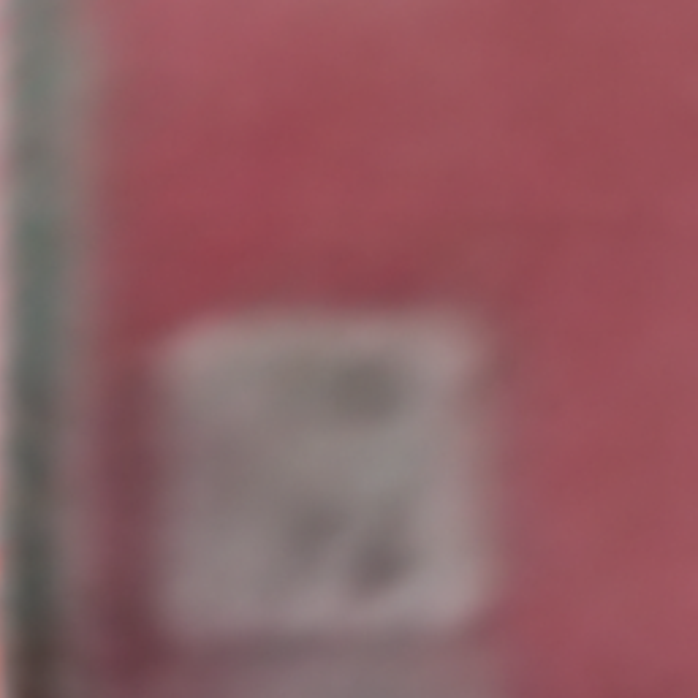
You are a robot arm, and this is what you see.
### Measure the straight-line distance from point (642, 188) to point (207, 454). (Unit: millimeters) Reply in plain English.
The distance of point (642, 188) from point (207, 454) is about 38 millimeters.

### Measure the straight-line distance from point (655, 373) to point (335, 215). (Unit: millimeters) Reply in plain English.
The distance of point (655, 373) from point (335, 215) is about 26 millimeters.

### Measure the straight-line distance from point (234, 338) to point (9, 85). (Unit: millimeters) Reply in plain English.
The distance of point (234, 338) from point (9, 85) is about 25 millimeters.

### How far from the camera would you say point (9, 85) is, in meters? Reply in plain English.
Relative to the camera, point (9, 85) sits at a depth of 0.107 meters.

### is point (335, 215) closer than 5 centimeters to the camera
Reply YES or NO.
NO.

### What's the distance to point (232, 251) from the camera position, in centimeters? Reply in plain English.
The z-distance from the camera to point (232, 251) is 10.6 centimeters.

